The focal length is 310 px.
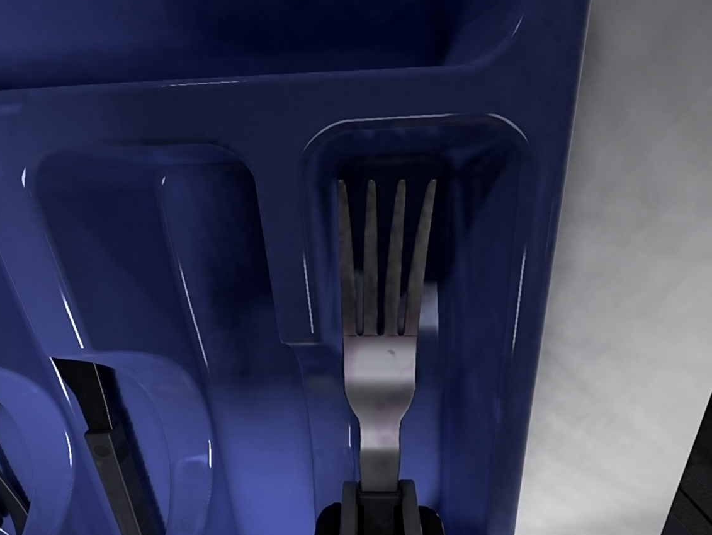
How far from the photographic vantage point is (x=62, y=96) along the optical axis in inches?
2.85

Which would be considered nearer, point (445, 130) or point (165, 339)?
point (445, 130)

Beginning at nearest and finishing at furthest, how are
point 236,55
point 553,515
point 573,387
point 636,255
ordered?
point 236,55 → point 636,255 → point 573,387 → point 553,515

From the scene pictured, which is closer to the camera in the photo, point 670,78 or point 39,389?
point 670,78

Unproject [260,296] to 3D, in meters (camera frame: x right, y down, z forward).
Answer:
(-0.041, 0.013, 0.134)

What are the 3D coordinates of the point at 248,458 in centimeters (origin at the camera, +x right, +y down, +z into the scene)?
(-5.6, 9.9, 16.1)

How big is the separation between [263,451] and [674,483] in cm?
22.6

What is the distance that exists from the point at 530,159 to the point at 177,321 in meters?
0.138

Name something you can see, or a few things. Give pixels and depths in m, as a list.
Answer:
- black knife (99, 412): 0.140 m
- fork (370, 353): 0.081 m

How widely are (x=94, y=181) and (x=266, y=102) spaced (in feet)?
0.210

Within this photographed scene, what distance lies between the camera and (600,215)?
12.3cm

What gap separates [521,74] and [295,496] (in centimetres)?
20.8

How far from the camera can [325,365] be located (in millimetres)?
130

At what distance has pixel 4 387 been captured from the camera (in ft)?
0.450

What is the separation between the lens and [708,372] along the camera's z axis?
0.474ft

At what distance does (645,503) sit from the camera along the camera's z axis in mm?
171

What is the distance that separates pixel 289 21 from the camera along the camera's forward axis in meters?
0.104

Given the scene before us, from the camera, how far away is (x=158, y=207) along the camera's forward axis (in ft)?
0.396
